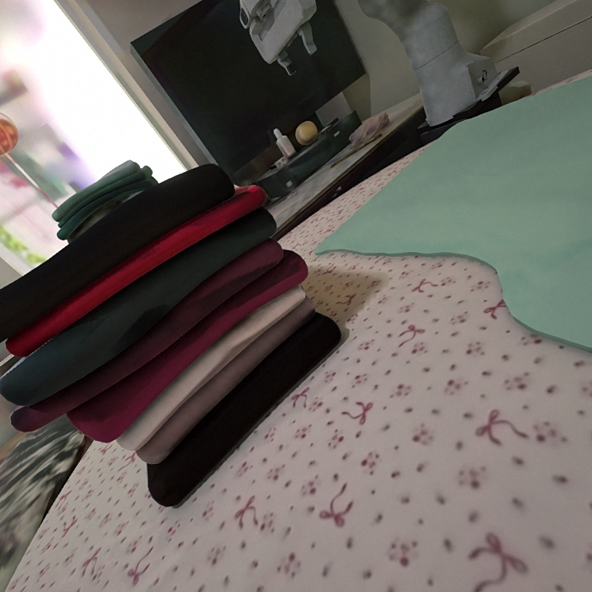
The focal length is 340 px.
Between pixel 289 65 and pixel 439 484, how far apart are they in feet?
2.660

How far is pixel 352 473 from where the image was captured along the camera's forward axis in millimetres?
263

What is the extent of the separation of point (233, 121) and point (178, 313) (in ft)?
3.567

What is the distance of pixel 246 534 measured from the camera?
10.87 inches

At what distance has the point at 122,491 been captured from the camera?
0.428 m

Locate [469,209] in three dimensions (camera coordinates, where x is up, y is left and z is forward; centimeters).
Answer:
(11.6, -23.3, 45.0)

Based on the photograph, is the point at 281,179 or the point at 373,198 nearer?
the point at 373,198

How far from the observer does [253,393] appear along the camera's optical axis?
366 millimetres

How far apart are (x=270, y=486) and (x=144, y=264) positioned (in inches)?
8.92

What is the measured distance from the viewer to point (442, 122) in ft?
2.802

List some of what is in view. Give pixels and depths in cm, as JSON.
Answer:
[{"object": "folded pale pink shirt", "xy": [253, 324], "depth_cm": 36.8}, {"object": "folded red shirt", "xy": [57, 317], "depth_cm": 27.5}, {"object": "folded black shirt", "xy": [159, 199], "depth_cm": 28.8}, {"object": "folded purple shirt", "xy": [68, 397], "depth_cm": 29.1}, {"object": "folded dark teal shirt", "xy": [179, 274], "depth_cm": 31.2}]

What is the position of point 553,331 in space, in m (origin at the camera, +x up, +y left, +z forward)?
(-0.026, -0.193, 0.250)

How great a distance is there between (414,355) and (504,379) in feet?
0.268

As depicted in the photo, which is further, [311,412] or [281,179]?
[281,179]

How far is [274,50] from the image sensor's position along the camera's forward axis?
2.330 feet

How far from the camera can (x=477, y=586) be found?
0.571 feet

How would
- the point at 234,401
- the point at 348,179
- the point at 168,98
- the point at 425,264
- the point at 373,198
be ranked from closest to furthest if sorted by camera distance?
the point at 234,401
the point at 425,264
the point at 373,198
the point at 348,179
the point at 168,98

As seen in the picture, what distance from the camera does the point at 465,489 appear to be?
211mm
